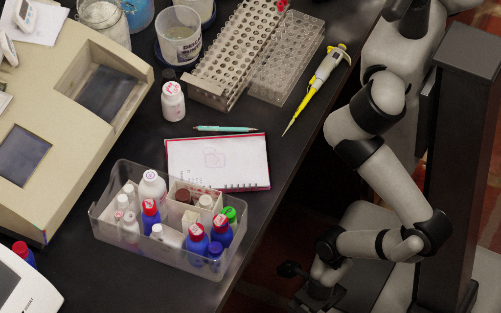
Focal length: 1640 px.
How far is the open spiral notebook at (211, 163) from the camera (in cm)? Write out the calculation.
Actual size ≈ 21.1 cm
Edge pixels: (167, 167), (269, 160)
Size in pixels = sqrt((269 - 167)^2 + (167 - 160)^2) = 102 px
Depth = focal length * actual size / size in pixels = 1640 * 21.1 / 102 = 339.3 cm
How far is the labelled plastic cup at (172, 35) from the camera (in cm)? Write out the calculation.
Actual size ≈ 9.4 cm
Edge pixels: (157, 36), (201, 34)
Size in pixels = sqrt((201 - 157)^2 + (36 - 34)^2) = 44 px
Depth = focal length * actual size / size in pixels = 1640 * 9.4 / 44 = 350.4 cm
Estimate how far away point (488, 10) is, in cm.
478.8
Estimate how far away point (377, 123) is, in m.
3.140
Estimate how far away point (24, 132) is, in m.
3.247
